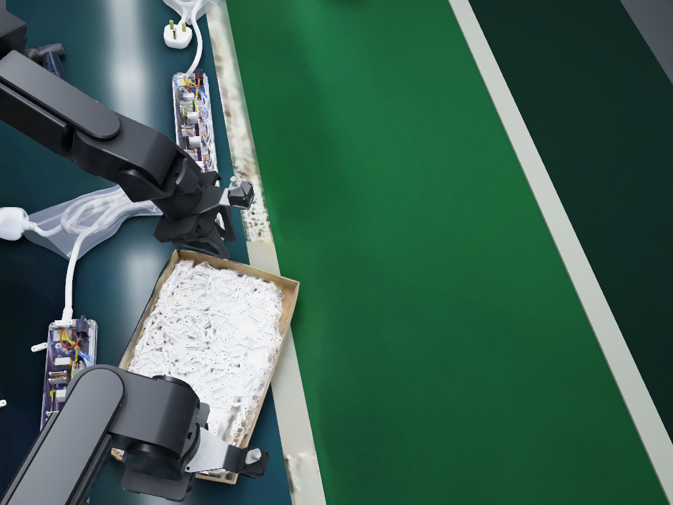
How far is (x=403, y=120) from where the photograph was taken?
1195 millimetres

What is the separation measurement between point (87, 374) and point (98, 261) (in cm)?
41.5

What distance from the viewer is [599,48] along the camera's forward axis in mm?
1367

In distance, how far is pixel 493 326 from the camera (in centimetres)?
100.0

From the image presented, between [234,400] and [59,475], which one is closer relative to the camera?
[59,475]

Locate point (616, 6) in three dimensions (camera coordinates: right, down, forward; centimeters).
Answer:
(61.4, -53.8, 144.8)

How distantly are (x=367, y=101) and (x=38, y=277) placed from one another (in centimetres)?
63.2

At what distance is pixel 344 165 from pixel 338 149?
0.04m

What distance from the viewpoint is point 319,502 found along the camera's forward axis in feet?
2.73

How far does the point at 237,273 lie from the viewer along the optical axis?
0.96m

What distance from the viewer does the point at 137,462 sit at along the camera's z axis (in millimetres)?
614

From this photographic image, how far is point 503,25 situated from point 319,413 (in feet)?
2.98

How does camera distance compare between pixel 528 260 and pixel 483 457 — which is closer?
pixel 483 457

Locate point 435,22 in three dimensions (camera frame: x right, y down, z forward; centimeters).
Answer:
(20.2, -47.0, 134.7)

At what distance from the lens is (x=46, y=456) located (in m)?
0.54

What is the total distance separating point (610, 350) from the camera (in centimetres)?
100.1

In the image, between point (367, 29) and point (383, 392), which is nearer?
point (383, 392)
